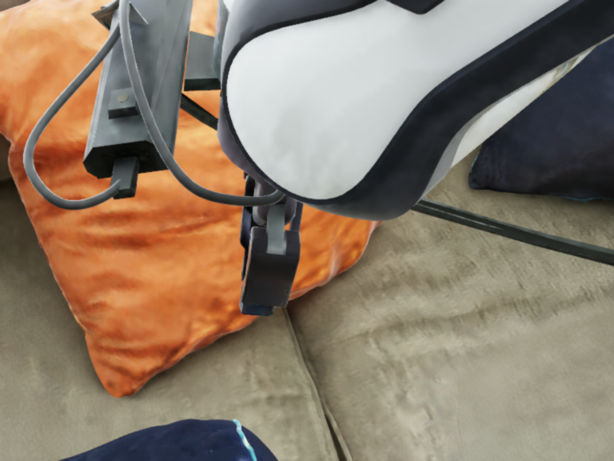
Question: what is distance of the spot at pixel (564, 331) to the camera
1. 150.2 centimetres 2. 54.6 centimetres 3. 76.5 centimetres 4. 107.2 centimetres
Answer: 4

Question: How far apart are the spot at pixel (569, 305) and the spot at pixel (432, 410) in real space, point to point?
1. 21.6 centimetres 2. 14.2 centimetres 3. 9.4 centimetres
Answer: 1

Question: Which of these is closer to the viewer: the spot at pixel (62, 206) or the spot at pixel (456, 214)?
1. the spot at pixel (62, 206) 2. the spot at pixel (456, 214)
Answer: 1

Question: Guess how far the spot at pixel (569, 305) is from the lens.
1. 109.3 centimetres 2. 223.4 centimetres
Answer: 1

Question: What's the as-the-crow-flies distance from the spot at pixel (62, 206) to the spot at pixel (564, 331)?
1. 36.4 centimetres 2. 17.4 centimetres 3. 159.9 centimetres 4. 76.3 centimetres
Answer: 4

